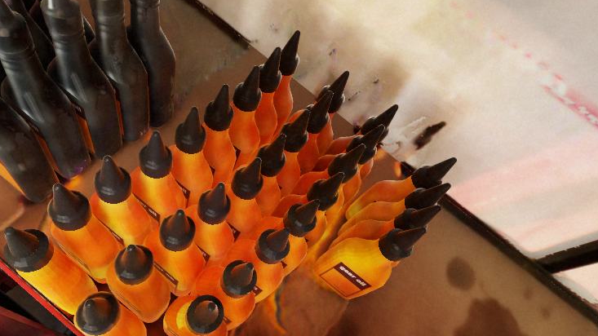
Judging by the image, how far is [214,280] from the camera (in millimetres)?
273

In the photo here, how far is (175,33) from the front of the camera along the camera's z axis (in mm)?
504

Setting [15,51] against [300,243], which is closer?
[15,51]

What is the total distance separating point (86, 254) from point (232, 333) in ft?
0.535

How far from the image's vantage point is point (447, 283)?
0.466 metres

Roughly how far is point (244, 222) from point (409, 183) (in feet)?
0.559

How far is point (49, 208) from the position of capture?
21.8cm

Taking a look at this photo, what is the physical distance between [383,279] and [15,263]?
0.293 meters

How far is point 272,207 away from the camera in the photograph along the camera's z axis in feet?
1.128

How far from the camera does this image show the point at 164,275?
29.8 cm

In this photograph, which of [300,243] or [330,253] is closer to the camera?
[300,243]

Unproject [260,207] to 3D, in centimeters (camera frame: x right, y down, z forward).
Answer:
(-3.8, 3.9, 34.0)

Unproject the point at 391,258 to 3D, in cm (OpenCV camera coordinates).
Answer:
(7.6, 7.7, 30.7)

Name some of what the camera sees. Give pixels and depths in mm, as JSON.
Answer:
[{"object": "black bottle", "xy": [59, 116], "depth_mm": 282}]

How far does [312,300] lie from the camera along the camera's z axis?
38.8 centimetres

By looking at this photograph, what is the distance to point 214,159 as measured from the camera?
338 mm

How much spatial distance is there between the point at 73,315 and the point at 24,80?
0.205m

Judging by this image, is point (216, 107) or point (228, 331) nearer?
point (216, 107)
